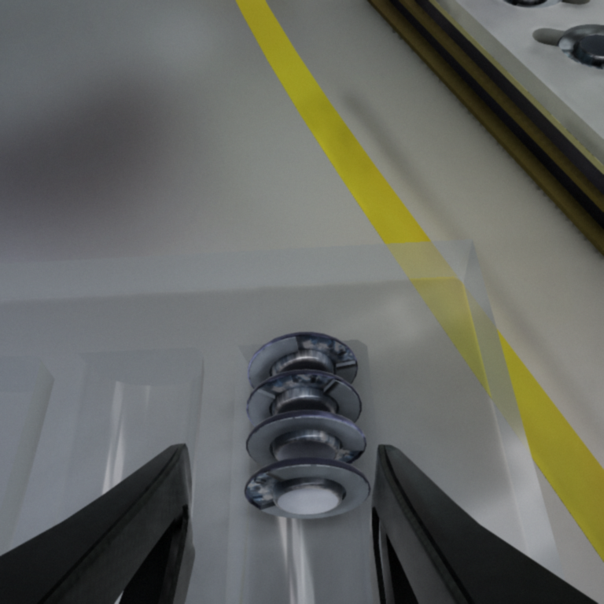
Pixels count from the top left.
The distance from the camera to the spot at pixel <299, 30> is 27 centimeters.
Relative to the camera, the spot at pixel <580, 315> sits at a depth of 17 centimeters.
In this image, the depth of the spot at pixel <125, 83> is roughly 25 centimeters.
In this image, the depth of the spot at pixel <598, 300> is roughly 17 centimeters.
